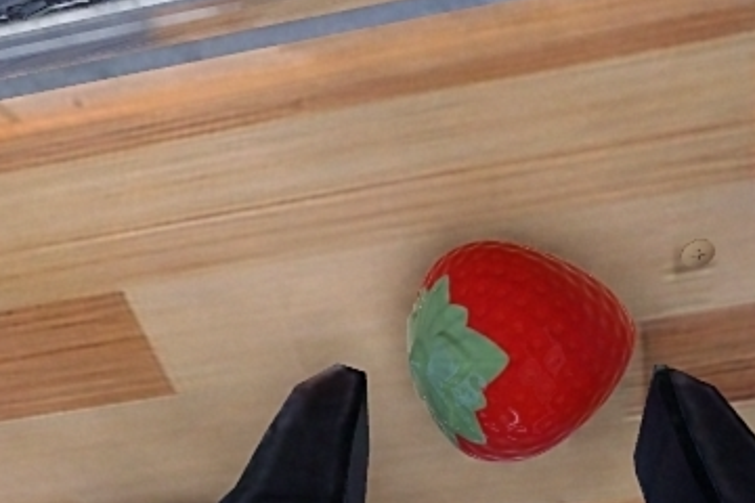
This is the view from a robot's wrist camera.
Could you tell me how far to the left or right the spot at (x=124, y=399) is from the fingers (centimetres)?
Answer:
8.7 centimetres left, more or less.
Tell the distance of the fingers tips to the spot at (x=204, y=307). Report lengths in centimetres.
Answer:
Distance is 6.9 centimetres.
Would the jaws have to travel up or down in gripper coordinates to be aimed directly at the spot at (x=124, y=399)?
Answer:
It's down in the gripper's frame.
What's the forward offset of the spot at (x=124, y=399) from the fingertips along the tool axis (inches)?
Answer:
About 1.1 inches along the axis.
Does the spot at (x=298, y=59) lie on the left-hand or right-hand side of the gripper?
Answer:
Confirmed: left.
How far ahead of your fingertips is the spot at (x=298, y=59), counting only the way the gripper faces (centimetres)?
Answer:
The spot at (x=298, y=59) is 2.8 centimetres ahead.
